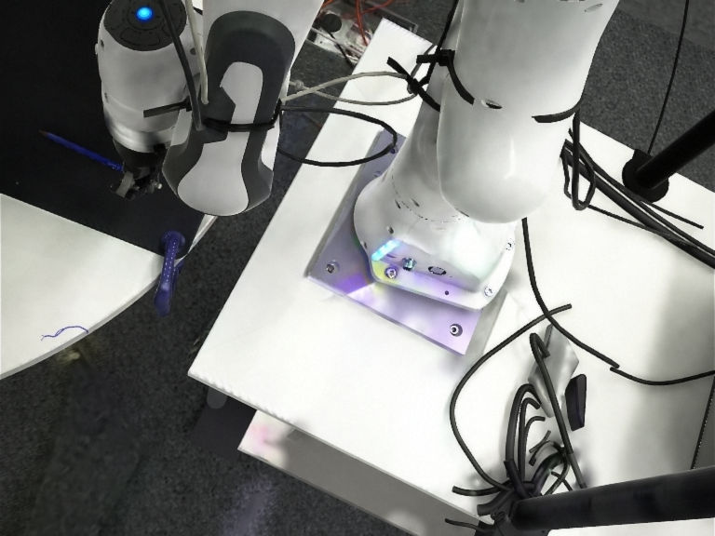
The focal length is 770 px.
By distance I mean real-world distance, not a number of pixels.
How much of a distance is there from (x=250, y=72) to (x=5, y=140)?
57.7 cm

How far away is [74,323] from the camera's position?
942mm

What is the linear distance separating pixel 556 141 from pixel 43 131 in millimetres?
662

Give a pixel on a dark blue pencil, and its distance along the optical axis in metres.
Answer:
[82,152], 0.974 metres

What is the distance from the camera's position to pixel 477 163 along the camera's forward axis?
0.64 m

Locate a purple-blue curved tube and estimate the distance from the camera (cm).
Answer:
[167, 286], 96.1 cm

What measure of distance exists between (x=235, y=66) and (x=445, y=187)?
0.21m

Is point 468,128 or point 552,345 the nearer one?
point 468,128

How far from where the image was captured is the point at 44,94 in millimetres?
1026

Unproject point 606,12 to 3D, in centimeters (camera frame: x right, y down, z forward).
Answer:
(17.6, -18.0, 54.1)

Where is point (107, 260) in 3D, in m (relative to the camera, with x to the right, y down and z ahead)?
(-0.318, -0.010, 0.975)

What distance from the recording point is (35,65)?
3.394 ft

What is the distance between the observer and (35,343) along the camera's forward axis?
0.92m

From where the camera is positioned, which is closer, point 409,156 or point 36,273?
point 409,156

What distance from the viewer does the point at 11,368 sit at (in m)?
0.91

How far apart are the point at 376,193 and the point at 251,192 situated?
0.28 m

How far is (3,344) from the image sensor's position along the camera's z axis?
916 millimetres

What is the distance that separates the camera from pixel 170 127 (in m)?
0.78

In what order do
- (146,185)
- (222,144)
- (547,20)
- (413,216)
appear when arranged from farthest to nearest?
(146,185) > (413,216) > (222,144) > (547,20)
